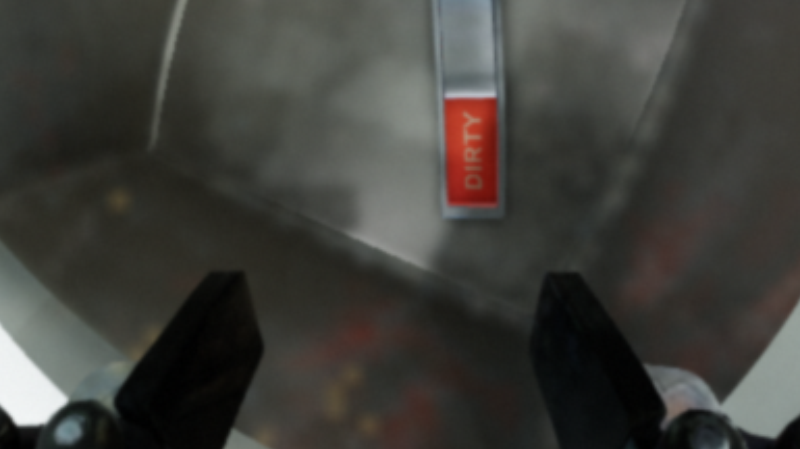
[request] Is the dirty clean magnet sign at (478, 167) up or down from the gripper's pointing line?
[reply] down
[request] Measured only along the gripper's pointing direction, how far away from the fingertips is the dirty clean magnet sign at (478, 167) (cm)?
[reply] 20.7cm
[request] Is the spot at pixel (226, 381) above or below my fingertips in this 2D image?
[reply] below
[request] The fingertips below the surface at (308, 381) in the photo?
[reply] no
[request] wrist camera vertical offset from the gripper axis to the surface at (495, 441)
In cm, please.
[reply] down 13.6cm
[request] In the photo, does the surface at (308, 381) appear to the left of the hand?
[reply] yes
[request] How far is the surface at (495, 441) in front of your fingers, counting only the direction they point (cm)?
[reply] 6.0cm
